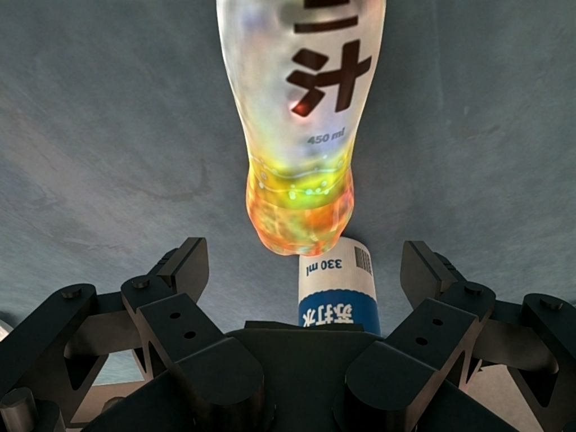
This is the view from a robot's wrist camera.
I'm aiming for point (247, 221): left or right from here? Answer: Left, I think.
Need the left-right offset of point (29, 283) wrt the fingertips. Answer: Just about 31.0 centimeters left.
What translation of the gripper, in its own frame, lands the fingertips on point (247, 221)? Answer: It's 4.8 centimeters left, 3.0 centimeters down and 12.7 centimeters forward.
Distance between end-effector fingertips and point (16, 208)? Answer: Estimated at 27.2 centimeters.
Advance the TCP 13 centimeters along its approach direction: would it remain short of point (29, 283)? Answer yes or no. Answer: Yes.
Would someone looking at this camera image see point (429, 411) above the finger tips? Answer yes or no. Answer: No.
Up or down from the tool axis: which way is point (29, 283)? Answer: In the gripper's frame, pointing straight at point (29, 283) requires the gripper to move down.
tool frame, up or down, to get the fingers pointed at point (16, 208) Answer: To aim directly at point (16, 208), the end effector must shift, in its own frame, down.
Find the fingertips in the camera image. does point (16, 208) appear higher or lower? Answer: In the camera image, point (16, 208) appears higher than the fingertips.
